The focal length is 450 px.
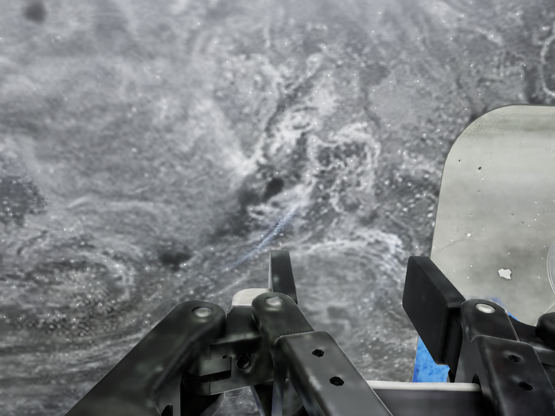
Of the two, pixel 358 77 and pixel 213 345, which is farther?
pixel 358 77

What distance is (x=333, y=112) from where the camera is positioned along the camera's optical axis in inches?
10.54

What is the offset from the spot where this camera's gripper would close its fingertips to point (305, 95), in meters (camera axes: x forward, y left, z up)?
(0.093, 0.009, 0.091)

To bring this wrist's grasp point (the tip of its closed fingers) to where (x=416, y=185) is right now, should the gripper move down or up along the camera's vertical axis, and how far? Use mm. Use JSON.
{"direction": "up", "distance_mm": 40}

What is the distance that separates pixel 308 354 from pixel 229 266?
204 mm

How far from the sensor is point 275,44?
25.3 cm

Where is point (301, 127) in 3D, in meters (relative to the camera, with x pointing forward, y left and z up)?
(0.269, -0.015, 0.048)

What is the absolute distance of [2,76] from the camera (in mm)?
246

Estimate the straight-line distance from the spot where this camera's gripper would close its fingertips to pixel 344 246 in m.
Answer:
0.126

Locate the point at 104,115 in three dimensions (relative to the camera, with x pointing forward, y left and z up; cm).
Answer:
(25.7, 9.8, 5.3)

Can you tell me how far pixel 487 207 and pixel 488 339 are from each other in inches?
15.33

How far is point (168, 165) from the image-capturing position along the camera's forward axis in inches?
10.57

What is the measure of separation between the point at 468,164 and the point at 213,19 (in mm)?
296

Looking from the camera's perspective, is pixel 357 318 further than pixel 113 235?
Yes

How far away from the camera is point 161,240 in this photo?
282 millimetres

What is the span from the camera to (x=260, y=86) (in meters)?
0.259

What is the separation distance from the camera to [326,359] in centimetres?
9.1

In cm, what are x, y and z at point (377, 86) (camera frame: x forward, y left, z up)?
(26.5, -5.8, 7.1)

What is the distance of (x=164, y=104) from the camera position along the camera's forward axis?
25.8cm

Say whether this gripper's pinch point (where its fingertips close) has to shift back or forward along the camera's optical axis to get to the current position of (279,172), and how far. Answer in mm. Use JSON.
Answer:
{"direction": "forward", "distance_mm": 106}

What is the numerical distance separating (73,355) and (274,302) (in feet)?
0.779

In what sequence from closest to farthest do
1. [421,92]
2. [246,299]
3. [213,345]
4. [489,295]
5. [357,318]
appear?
1. [213,345]
2. [246,299]
3. [421,92]
4. [357,318]
5. [489,295]

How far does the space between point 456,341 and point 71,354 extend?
26.3 cm

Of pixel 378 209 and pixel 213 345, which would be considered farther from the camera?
pixel 378 209

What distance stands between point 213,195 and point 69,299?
116 millimetres

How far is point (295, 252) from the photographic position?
0.293 meters

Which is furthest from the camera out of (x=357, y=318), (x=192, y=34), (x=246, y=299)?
(x=357, y=318)
